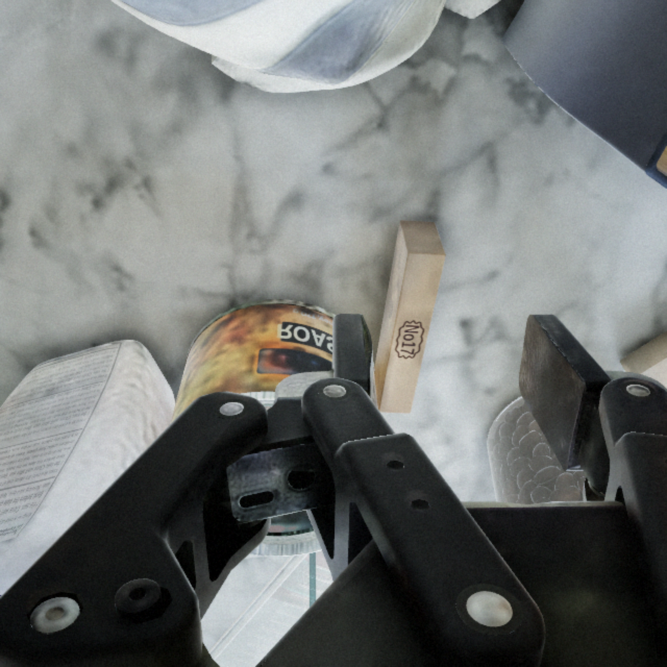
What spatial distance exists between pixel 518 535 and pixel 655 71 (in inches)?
3.64

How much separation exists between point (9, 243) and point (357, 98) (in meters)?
0.14

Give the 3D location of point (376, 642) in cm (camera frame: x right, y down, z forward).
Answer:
(0.5, 3.5, 7.6)

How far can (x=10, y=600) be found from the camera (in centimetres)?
7.7

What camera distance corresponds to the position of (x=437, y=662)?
2.81 inches

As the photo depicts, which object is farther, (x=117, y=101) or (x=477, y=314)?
(x=477, y=314)

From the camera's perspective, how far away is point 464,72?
229mm

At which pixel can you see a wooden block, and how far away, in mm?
[416, 281], 245 mm

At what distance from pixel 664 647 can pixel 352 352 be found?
0.08 metres

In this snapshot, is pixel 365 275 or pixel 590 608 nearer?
pixel 590 608

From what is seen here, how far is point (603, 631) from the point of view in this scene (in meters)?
0.08

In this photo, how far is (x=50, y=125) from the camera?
237 mm

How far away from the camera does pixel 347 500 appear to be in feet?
0.33

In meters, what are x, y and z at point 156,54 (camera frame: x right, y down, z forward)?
(-0.059, -0.093, 0.224)

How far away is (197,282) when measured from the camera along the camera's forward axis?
274 millimetres

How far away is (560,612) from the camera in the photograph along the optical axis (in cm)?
7.9

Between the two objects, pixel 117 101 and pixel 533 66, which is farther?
pixel 117 101

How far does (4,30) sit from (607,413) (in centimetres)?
21.6
